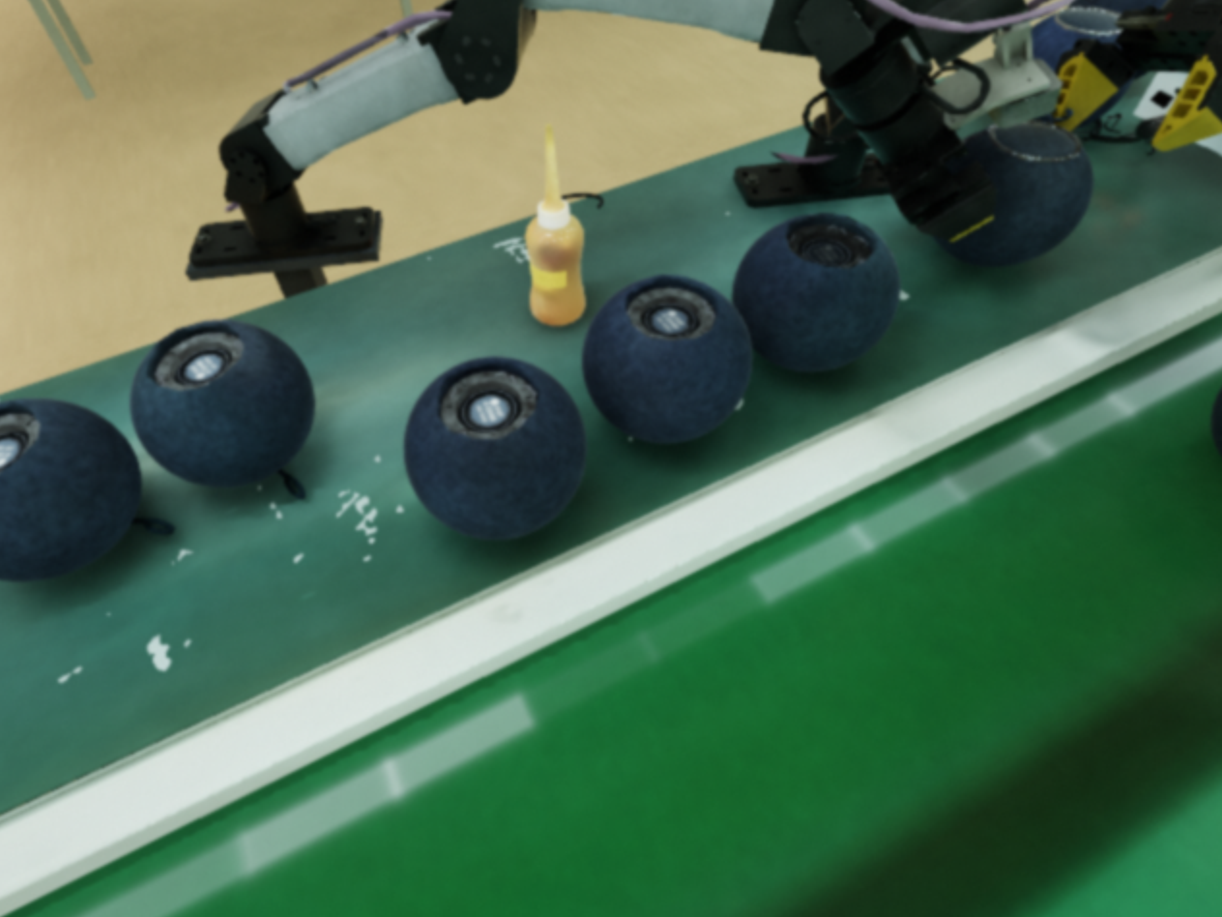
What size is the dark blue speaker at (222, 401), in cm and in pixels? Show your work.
Real size ≈ 12.6 cm
Edges: (212, 487), (233, 319)
Size in pixels = sqrt((233 - 212)^2 + (487 - 319)^2) = 169 px
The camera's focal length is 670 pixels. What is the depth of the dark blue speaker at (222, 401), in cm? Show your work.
Depth = focal length * real size / size in pixels = 670 * 12.6 / 169 = 50.0 cm
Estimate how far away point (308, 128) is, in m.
0.620
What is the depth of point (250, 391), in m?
0.476
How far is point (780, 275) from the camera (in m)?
0.519
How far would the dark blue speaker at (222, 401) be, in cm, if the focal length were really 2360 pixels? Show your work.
Depth = focal length * real size / size in pixels = 2360 * 12.6 / 169 = 176.0 cm
